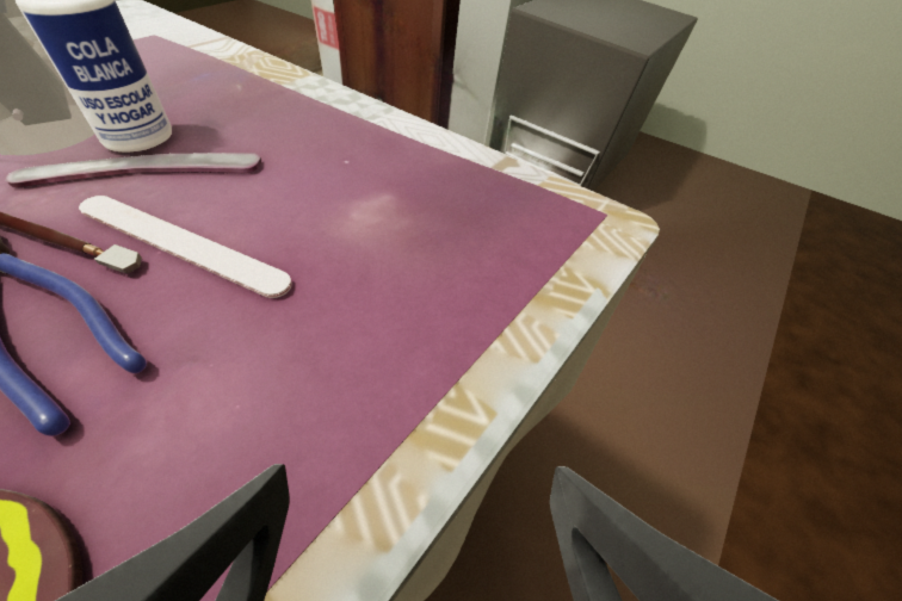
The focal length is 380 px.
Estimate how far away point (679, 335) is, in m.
1.17
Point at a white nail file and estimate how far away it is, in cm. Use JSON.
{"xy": [205, 258], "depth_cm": 24.1}
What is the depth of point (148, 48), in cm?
46.7
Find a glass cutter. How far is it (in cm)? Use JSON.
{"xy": [119, 256], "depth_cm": 23.5}
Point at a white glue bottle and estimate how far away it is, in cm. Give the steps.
Position in the image: (85, 33)
Edges: (64, 82), (133, 41)
Size in the image = sqrt((133 - 64)^2 + (82 - 41)^2) = 80 px
True size: about 5.8 cm
Distance from the camera = focal length * true size / size in the image = 380 * 5.8 / 80 = 27.6 cm
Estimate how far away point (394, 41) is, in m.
1.47
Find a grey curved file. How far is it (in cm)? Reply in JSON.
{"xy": [138, 162], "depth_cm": 30.4}
